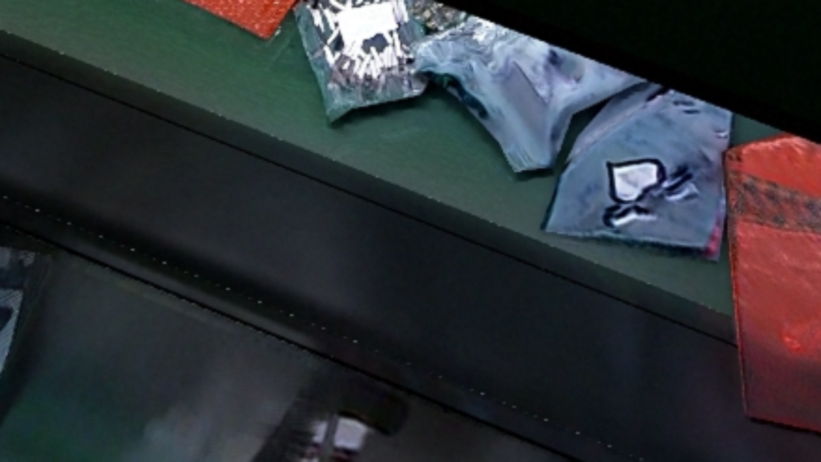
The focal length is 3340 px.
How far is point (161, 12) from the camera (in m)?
4.208
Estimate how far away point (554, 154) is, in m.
4.021
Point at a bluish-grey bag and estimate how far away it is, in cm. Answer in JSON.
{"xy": [666, 171], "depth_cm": 400.6}
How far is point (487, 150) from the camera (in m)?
4.051
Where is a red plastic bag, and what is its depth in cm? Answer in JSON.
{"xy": [793, 225], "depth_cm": 394.3}
